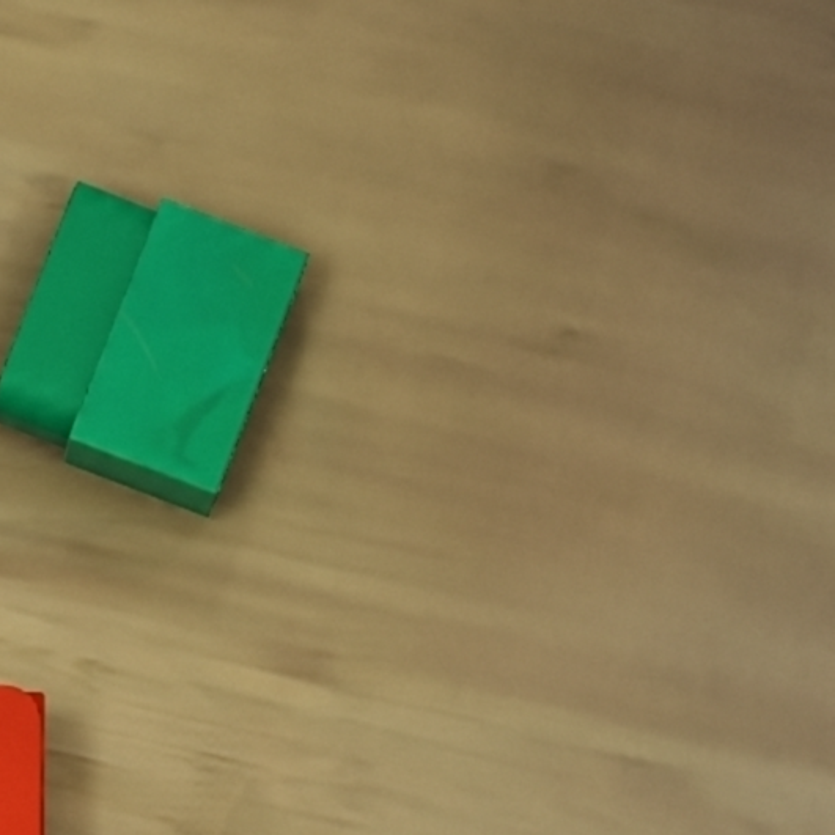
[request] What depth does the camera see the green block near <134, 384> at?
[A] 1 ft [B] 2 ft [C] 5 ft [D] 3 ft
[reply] C
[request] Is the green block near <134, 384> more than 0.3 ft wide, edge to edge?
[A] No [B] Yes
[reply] A
